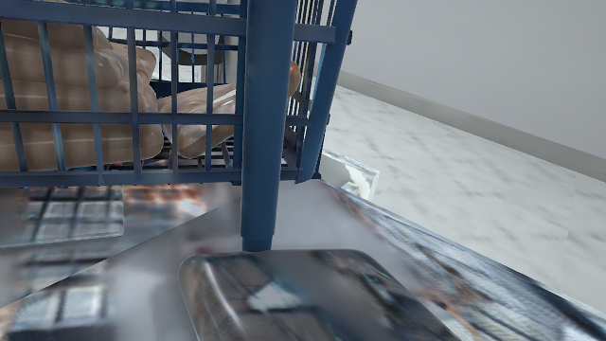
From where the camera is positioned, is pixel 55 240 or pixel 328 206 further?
pixel 328 206

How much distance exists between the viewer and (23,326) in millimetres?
209

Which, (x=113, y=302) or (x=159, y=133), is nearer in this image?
(x=113, y=302)

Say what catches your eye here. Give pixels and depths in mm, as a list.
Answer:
- blue crate (271, 52): 198 mm

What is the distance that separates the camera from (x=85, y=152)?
236 millimetres

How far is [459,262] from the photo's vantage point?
30.5 centimetres

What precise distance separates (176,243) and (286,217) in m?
0.088

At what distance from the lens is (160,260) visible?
262 mm

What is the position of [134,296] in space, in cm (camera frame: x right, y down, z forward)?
(-10.0, 7.4, 23.5)

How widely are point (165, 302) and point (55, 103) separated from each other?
0.126 meters

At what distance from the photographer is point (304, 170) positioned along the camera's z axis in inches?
10.53

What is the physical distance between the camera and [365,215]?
34.0cm

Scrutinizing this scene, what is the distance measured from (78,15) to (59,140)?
2.69 inches

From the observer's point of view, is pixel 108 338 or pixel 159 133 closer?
pixel 108 338

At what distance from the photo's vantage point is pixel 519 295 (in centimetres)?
28.4

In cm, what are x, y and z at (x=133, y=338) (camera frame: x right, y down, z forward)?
(-9.1, 9.0, 21.2)

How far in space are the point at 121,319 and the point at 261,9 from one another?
0.182 m

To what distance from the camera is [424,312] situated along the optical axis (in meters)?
0.215
